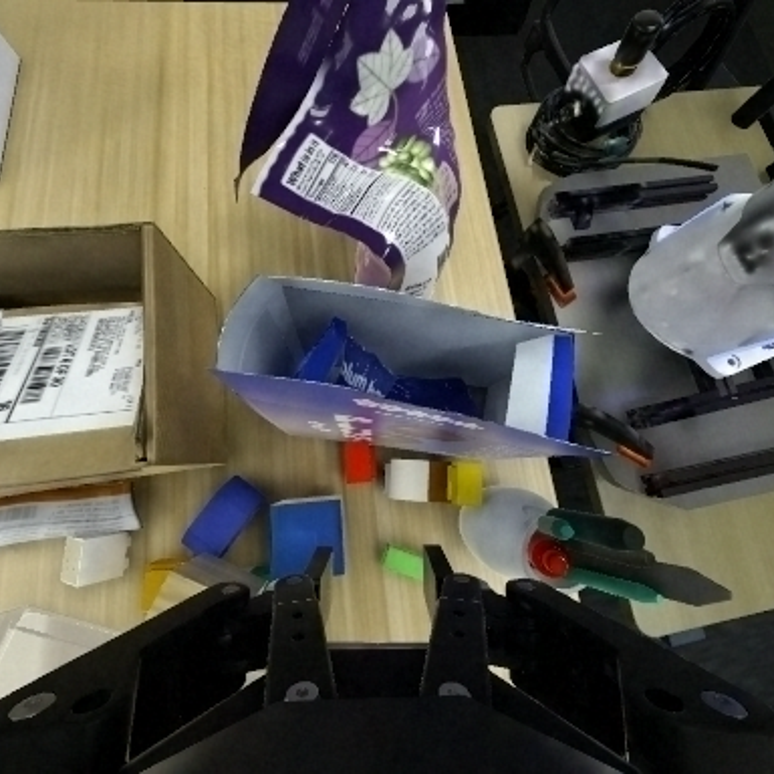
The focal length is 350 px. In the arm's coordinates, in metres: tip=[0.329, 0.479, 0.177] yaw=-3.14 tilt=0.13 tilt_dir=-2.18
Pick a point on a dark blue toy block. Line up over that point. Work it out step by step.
Dark blue toy block: pixel (224, 517)
Where the gripper would land: (365, 521)
Offset right in the picture ≈ -0.110 m
Offset up in the picture ≈ 0.007 m
Picture right, in the arm's axes = (cos(yaw), sin(yaw)) = (cos(-3.14), sin(-3.14)) = (-1.000, -0.002)
Picture up, in the arm's axes = (-sin(yaw), cos(yaw)) = (0.002, -1.000)
Move = offset right · picture right + offset up · picture up = -0.110 · (-1.000, -0.002) + 0.007 · (0.002, -1.000) = (0.110, -0.007) m
Target = tip + move = (0.329, 0.479) + (0.110, -0.007) = (0.439, 0.472) m
Length of the move = √(0.110² + (-0.007)²) = 0.110 m
Lined up to begin with (within 0.02 m)? 0.110 ≥ 0.02, so no
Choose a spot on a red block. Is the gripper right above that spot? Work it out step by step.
Red block: pixel (355, 454)
Where the gripper would land: (365, 521)
Offset right in the picture ≈ -0.010 m
Offset up in the picture ≈ 0.055 m
Picture right, in the arm's axes = (cos(yaw), sin(yaw)) = (cos(-3.14), sin(-3.14)) = (-1.000, -0.002)
Picture up, in the arm's axes = (-sin(yaw), cos(yaw)) = (0.002, -1.000)
Move = offset right · picture right + offset up · picture up = -0.010 · (-1.000, -0.002) + 0.055 · (0.002, -1.000) = (0.010, -0.055) m
Target = tip + move = (0.329, 0.479) + (0.010, -0.055) = (0.339, 0.424) m
Length of the move = √(0.010² + (-0.055)²) = 0.056 m
Lined up (within 0.02 m)? 0.056 ≥ 0.02, so no
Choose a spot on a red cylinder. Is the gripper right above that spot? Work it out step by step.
Red cylinder: pixel (549, 557)
Where the gripper would land: (365, 521)
Offset right in the picture ≈ 0.090 m
Offset up in the picture ≈ -0.001 m
Picture right, in the arm's axes = (cos(yaw), sin(yaw)) = (cos(-3.14), sin(-3.14)) = (-1.000, -0.002)
Picture up, in the arm's axes = (-sin(yaw), cos(yaw)) = (0.002, -1.000)
Move = offset right · picture right + offset up · picture up = 0.090 · (-1.000, -0.002) + (-0.001) · (0.002, -1.000) = (-0.090, 0.001) m
Target = tip + move = (0.329, 0.479) + (-0.090, 0.001) = (0.239, 0.480) m
Length of the move = √((-0.090)² + 0.001²) = 0.090 m
Lined up (within 0.02 m)? 0.090 ≥ 0.02, so no
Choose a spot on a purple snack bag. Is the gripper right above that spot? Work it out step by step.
Purple snack bag: pixel (377, 117)
Where the gripper would land: (365, 521)
Offset right in the picture ≈ 0.000 m
Offset up in the picture ≈ 0.287 m
Picture right, in the arm's axes = (cos(yaw), sin(yaw)) = (cos(-3.14), sin(-3.14)) = (-1.000, -0.002)
Picture up, in the arm's axes = (-sin(yaw), cos(yaw)) = (0.002, -1.000)
Move = offset right · picture right + offset up · picture up = 0.000 · (-1.000, -0.002) + 0.287 · (0.002, -1.000) = (0.001, -0.287) m
Target = tip + move = (0.329, 0.479) + (0.001, -0.287) = (0.330, 0.192) m
Length of the move = √(0.001² + (-0.287)²) = 0.287 m
Lined up (within 0.02 m)? 0.287 ≥ 0.02, so no
